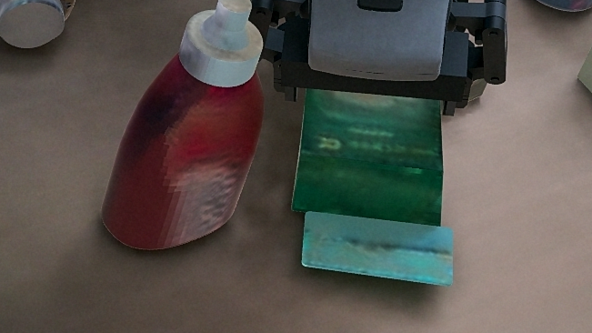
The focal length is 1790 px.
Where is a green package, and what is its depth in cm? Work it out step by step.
Location: (358, 183)
Edges: (294, 179), (441, 193)
Span in the image = sqrt((441 - 294)^2 + (193 - 179)^2) = 148 px
Actual span: about 8.4 cm
Distance = focal length * actual span / span in the image = 1790 * 8.4 / 148 = 101.6 cm
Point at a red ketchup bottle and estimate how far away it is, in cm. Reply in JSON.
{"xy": [178, 178], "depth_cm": 94.0}
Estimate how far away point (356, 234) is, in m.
1.020
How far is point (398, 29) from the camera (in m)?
0.844
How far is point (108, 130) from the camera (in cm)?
104.0
